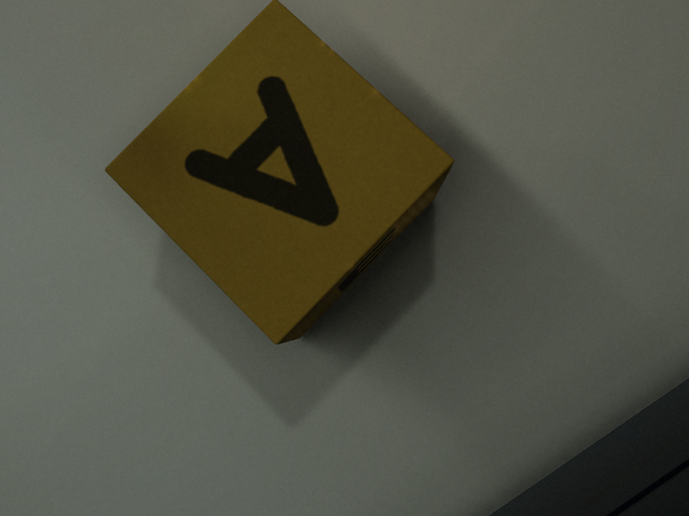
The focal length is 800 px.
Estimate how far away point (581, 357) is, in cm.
19.2
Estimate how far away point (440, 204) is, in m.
0.20
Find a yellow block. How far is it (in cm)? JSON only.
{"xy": [263, 151], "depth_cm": 15.8}
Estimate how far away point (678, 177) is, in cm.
19.6
